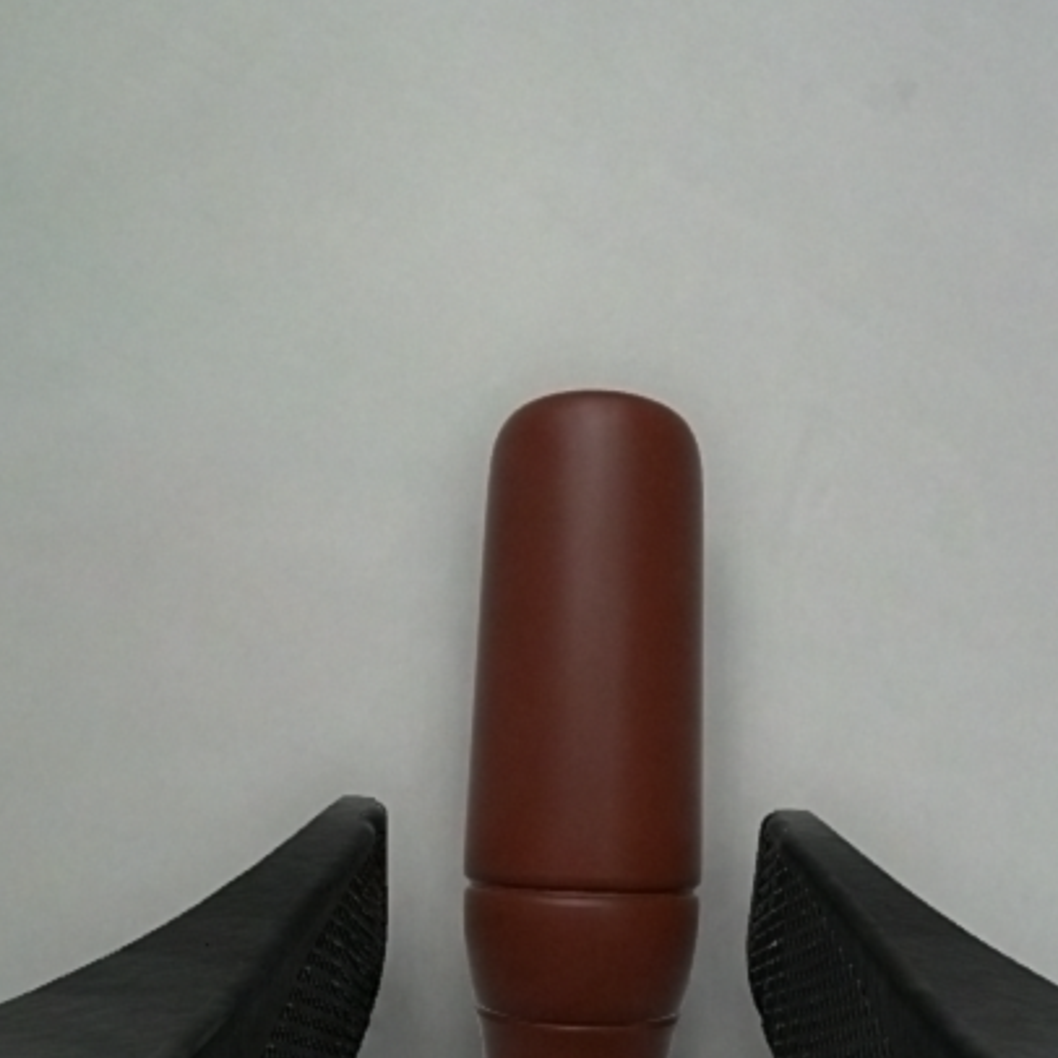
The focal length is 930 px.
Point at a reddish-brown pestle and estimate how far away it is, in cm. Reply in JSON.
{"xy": [603, 798], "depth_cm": 10.8}
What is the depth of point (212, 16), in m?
0.176
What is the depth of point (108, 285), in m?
0.160
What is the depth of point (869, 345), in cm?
16.1
